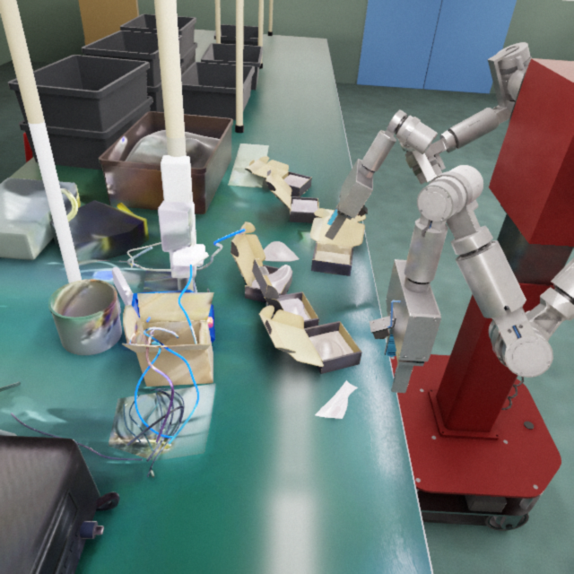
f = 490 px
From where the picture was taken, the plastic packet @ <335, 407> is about 90.5 centimetres away.
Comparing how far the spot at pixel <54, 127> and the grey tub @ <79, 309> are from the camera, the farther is the spot at pixel <54, 127>.
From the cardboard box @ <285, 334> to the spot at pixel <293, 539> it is 37.6 centimetres.
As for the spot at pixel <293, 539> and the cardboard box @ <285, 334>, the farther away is the cardboard box @ <285, 334>.
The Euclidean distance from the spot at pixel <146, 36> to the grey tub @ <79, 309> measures 182.9 centimetres.
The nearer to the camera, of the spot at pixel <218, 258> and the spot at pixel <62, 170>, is the spot at pixel <218, 258>.
